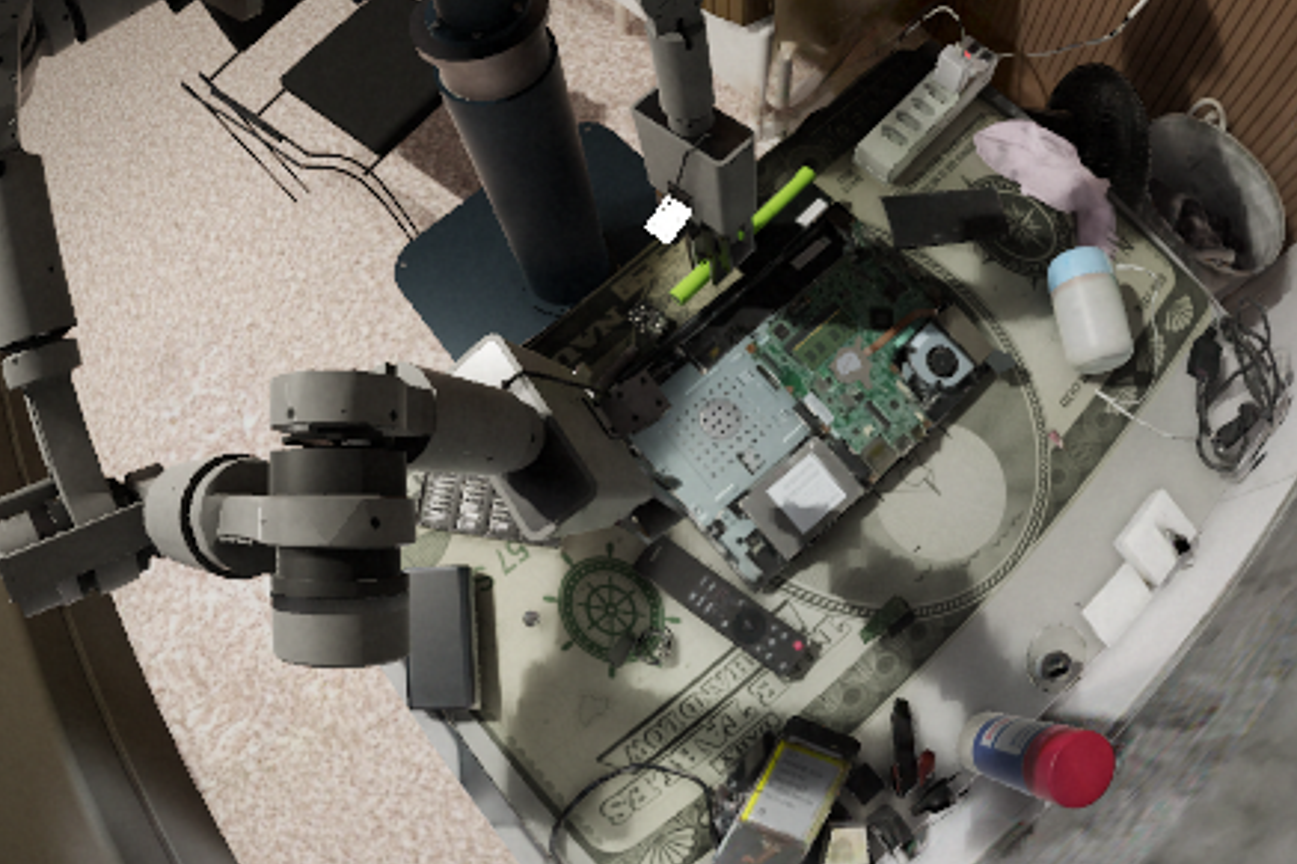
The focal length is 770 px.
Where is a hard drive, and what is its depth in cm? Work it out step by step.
Position in the image: (829, 482)
Opposite edges: (777, 469), (826, 525)
Span in pixels = sqrt((826 - 777)^2 + (525 - 469)^2) = 74 px
Physical span ≈ 6.9 cm
Depth = focal length * physical span / span in pixels = 770 * 6.9 / 74 = 71.8 cm
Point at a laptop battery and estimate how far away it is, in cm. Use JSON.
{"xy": [796, 203], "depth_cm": 73.3}
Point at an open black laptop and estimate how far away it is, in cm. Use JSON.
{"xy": [713, 452], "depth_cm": 70.4}
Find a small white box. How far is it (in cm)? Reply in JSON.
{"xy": [1156, 518], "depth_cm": 59.0}
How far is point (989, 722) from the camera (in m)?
0.544
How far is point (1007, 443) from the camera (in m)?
0.670
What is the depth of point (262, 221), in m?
1.872
